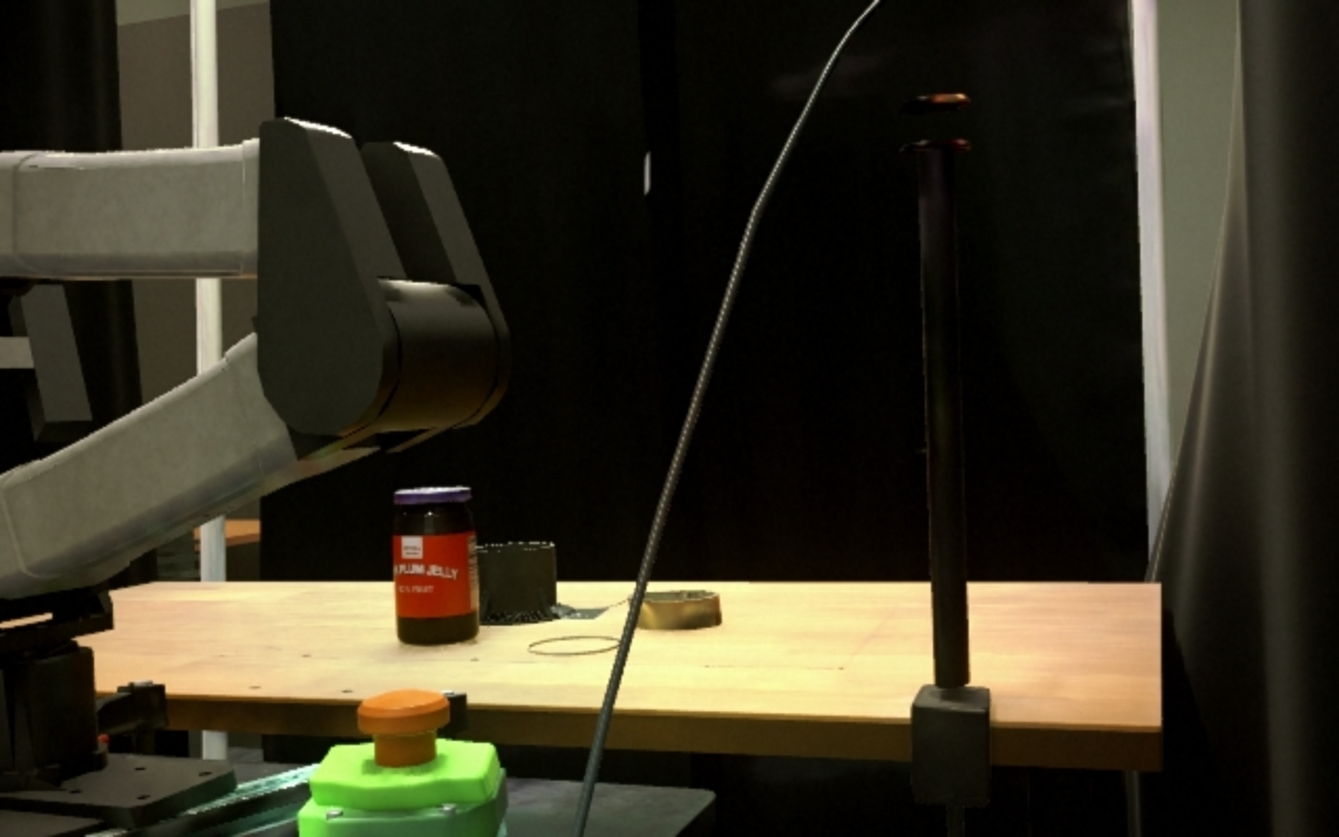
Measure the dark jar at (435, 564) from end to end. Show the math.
Actual size ≈ 12.0 cm
Edges: (432, 504), (439, 646)
Size in pixels = √((439 − 432)² + (646 − 504)²) = 142 px
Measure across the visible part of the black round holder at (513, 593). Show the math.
Actual size ≈ 7.1 cm
Edges: (539, 544), (544, 621)
Size in pixels = √((544 − 539)² + (621 − 544)²) = 77 px
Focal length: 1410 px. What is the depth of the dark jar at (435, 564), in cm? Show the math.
Depth = focal length × actual size ÷ size in pixels = 1410 × 12.0 ÷ 142 = 119.2 cm
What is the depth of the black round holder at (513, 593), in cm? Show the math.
Depth = focal length × actual size ÷ size in pixels = 1410 × 7.1 ÷ 77 = 130.0 cm
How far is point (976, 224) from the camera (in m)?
1.689
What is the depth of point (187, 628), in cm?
136.5
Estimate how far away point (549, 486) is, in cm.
186.3
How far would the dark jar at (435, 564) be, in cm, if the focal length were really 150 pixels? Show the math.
Depth = focal length × actual size ÷ size in pixels = 150 × 12.0 ÷ 142 = 12.7 cm
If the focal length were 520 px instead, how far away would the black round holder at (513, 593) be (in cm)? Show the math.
Depth = focal length × actual size ÷ size in pixels = 520 × 7.1 ÷ 77 = 47.9 cm
